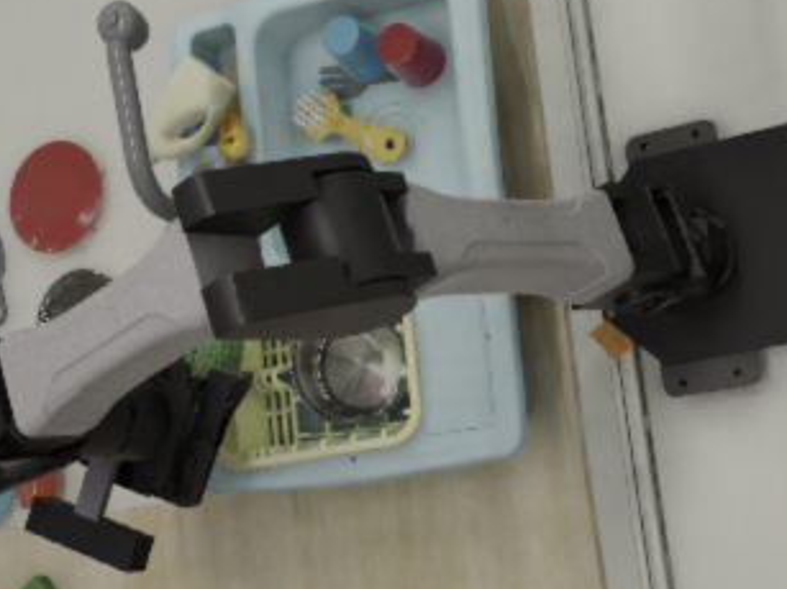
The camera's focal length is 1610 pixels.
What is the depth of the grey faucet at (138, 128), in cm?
113.5
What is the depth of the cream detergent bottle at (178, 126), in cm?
135.9
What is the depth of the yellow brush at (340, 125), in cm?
133.0
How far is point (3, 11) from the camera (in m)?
1.55
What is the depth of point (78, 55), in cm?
150.4
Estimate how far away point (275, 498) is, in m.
1.33
